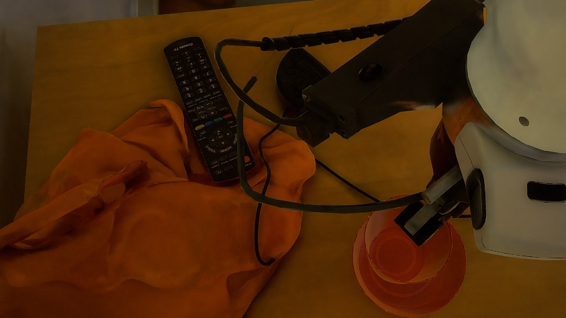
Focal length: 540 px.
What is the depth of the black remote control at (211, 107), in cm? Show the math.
True size ~ 4.9 cm
Edge pixels: (188, 116), (228, 101)
Apparent size = sqrt((228 - 188)**2 + (116 - 101)**2) = 43 px
Depth = focal length * true size / apparent size = 540 * 4.9 / 43 = 61.5 cm
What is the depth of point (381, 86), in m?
0.33
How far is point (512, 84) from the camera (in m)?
0.26
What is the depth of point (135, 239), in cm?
44.8
